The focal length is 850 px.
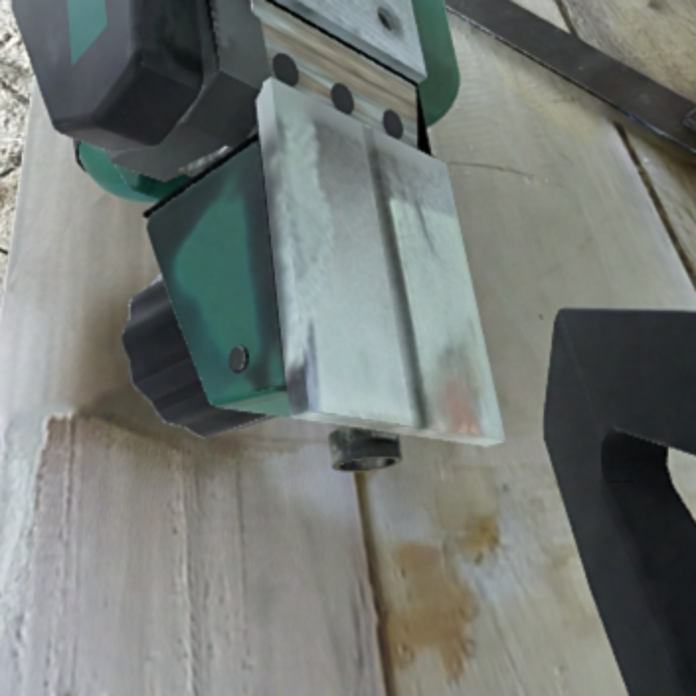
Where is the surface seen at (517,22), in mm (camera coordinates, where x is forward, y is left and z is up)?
(423, -86, 165)

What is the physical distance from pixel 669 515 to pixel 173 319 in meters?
0.179

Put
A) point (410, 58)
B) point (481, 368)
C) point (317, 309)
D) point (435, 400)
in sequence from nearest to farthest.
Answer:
point (317, 309), point (435, 400), point (481, 368), point (410, 58)

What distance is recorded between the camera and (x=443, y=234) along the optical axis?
245mm

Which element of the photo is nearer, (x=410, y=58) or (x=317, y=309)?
(x=317, y=309)

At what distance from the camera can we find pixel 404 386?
8.17 inches

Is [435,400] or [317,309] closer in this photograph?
[317,309]

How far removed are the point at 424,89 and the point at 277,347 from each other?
154 mm

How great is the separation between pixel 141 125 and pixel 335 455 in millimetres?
95

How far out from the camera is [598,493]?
0.077 meters

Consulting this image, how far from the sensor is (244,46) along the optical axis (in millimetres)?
209

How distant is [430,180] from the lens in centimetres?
25.0

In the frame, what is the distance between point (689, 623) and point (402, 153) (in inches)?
7.56

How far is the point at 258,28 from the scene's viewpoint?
0.715 feet

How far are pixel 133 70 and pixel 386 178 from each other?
77 millimetres

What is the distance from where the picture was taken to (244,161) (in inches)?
8.26

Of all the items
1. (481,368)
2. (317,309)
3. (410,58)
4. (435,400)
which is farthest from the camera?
(410,58)

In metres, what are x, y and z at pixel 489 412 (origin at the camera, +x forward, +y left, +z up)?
(0.232, -0.037, -0.016)

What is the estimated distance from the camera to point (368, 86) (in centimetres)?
25.3

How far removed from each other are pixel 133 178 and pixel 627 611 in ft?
0.676

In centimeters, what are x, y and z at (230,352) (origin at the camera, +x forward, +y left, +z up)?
(20.0, 2.8, -0.1)

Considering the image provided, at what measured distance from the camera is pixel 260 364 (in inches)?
7.62
